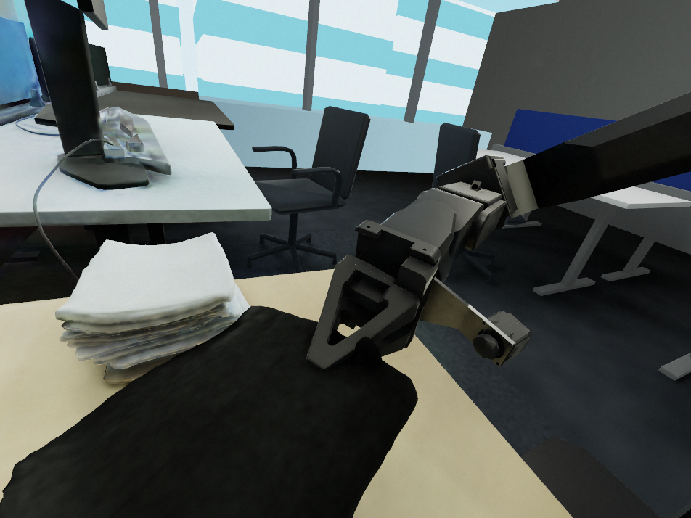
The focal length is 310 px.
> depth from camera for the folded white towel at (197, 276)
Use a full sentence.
In this image, the depth of the folded white towel at (197, 276) is roughly 38.1 centimeters.
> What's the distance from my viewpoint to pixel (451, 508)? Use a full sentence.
The scene depth at pixel (451, 508) is 28.1 centimeters.
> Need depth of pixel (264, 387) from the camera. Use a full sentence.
Pixel (264, 387) lies at roughly 17.4 centimeters from the camera.
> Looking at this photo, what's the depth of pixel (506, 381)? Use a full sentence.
By my estimate, pixel (506, 381) is 142.3 centimeters from the camera.
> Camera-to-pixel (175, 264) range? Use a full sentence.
Seen from the camera, pixel (175, 264) lies at a depth of 40.0 centimeters.
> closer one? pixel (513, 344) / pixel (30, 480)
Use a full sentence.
When pixel (513, 344) and pixel (30, 480) are compared by distance to the camera, the closer is pixel (30, 480).
